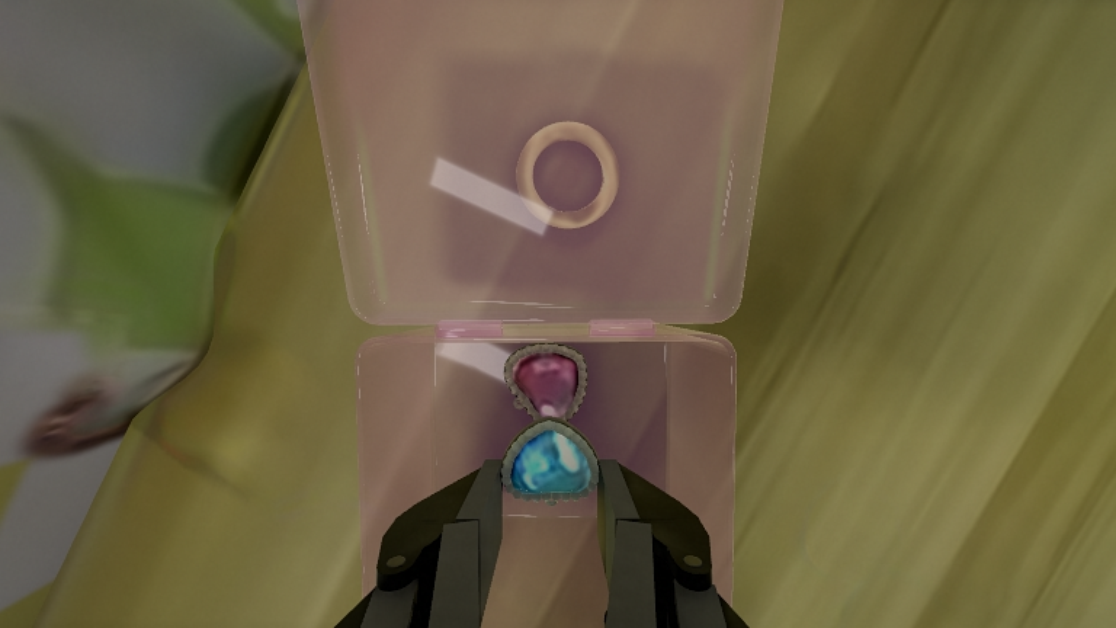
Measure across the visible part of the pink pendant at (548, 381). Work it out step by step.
Physical size ~ 3.1 cm
Opposite edges: (505, 381), (586, 381)
Size in pixels = 586 - 505 = 81 px
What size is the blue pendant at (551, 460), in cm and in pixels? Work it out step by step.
Physical size ~ 3.2 cm
Opposite edges: (504, 452), (598, 469)
Size in pixels = sqrt((598 - 504)**2 + (469 - 452)**2) = 96 px
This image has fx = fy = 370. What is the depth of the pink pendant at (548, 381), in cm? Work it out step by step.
Distance = focal length * physical size / size in pixels = 370 * 3.1 / 81 = 14.2 cm
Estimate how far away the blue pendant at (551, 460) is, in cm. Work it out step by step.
Distance = focal length * physical size / size in pixels = 370 * 3.2 / 96 = 12.3 cm
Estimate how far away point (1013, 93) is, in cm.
14.2
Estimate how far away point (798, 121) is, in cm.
14.2
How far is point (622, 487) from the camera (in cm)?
10.6
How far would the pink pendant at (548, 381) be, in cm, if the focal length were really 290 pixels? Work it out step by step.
Distance = focal length * physical size / size in pixels = 290 * 3.1 / 81 = 11.1 cm
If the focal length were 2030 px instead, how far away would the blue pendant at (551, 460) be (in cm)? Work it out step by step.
Distance = focal length * physical size / size in pixels = 2030 * 3.2 / 96 = 67.7 cm
